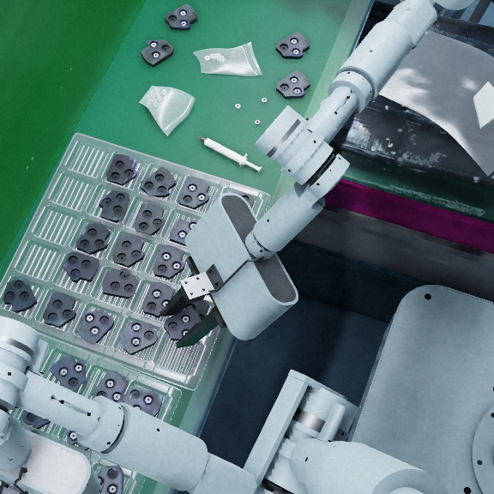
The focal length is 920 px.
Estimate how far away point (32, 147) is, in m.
1.369
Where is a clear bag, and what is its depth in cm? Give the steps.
Position in the image: (221, 57)
Edges: (200, 67), (255, 58)
Span in the image = sqrt((255 - 200)^2 + (67 - 58)^2) = 56 px
Physical span: about 8.4 cm
Distance from the camera = focal length * physical span / span in the image = 920 * 8.4 / 56 = 138.0 cm
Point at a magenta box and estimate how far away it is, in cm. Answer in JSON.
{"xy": [350, 192], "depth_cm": 156.9}
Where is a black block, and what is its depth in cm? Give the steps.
Position in the image: (14, 291)
Edges: (4, 302), (31, 289)
Span in the image = sqrt((31 - 4)^2 + (302 - 289)^2) = 30 px
Physical span: about 4.0 cm
Distance from the camera = focal length * physical span / span in the image = 920 * 4.0 / 30 = 122.7 cm
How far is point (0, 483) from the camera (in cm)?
115.4
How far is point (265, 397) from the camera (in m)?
1.966
